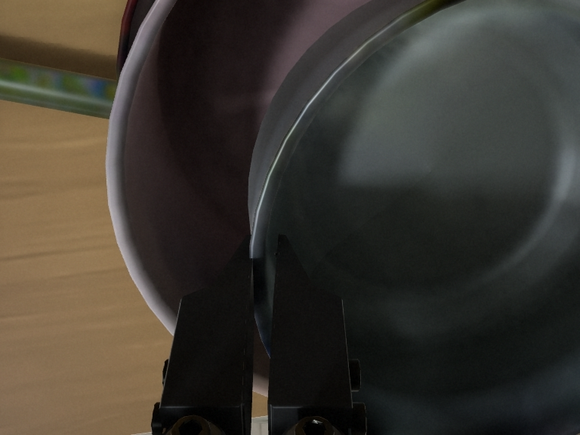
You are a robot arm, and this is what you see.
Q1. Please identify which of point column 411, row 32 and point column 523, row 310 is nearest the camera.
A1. point column 411, row 32

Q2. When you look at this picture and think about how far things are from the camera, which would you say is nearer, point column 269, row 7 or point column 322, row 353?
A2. point column 322, row 353

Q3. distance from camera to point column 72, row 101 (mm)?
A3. 201

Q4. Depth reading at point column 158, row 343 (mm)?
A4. 331

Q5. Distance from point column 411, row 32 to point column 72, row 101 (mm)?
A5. 110

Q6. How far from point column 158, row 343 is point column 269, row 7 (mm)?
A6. 191

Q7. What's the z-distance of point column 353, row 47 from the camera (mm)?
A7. 123

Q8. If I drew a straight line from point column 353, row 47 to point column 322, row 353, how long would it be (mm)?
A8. 61

